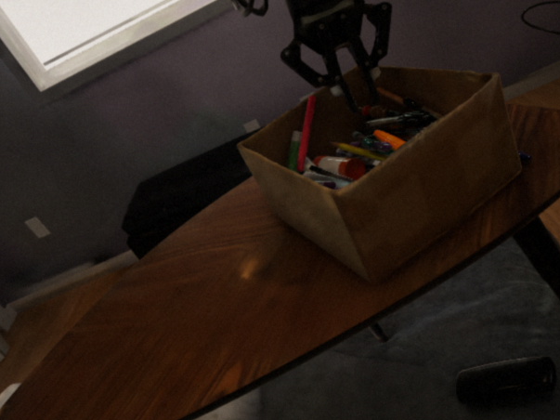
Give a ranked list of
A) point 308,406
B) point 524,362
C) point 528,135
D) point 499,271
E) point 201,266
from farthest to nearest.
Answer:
point 499,271, point 308,406, point 524,362, point 201,266, point 528,135

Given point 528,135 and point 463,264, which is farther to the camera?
point 528,135

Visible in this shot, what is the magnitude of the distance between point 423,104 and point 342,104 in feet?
0.379

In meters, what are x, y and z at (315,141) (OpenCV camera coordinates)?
(0.047, -0.090, 0.639)

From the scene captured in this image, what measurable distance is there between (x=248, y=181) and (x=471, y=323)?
0.514 m

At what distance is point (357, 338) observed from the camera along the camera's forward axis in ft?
3.432

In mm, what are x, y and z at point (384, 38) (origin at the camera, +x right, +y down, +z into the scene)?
(116, -189, 534)

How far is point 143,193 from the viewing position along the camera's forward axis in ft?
7.571

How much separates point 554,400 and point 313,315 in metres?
0.526

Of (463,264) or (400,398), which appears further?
(400,398)

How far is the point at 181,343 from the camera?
0.504m

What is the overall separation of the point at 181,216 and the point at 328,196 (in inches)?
69.63

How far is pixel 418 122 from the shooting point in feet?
1.710

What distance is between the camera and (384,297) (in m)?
0.434

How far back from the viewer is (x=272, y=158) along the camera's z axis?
0.616 m

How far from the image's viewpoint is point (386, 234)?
43.0 centimetres

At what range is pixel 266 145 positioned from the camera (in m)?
0.606
